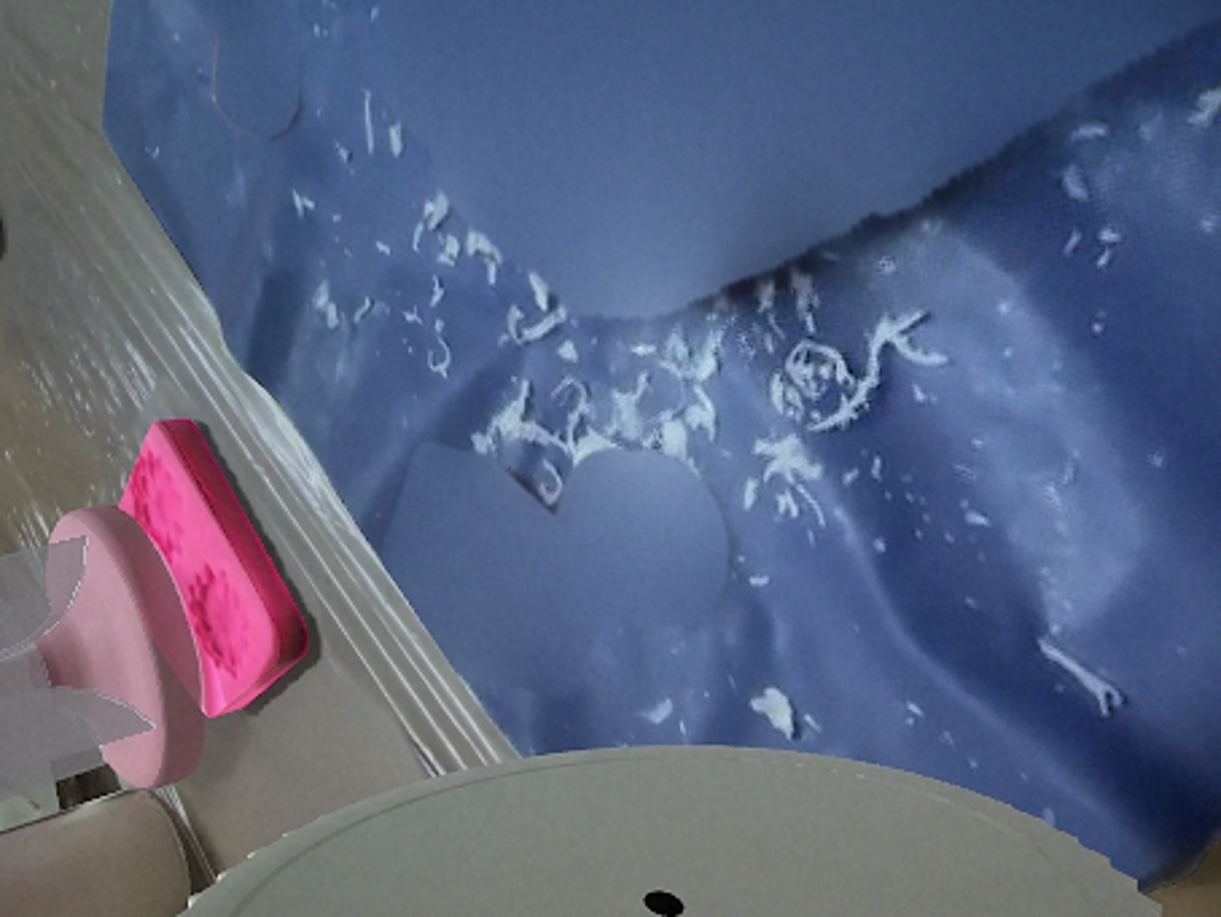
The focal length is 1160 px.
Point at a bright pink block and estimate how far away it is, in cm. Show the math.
Pixel: (173, 512)
Opposite edges: (153, 422), (263, 690)
Apparent size = √((263 - 153)² + (690 - 422)²) = 290 px
Physical size ≈ 8.5 cm
Distance = focal length × physical size / apparent size = 1160 × 8.5 / 290 = 34.0 cm
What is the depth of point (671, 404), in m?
0.220
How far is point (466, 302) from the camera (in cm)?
25.3
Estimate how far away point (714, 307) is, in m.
0.210
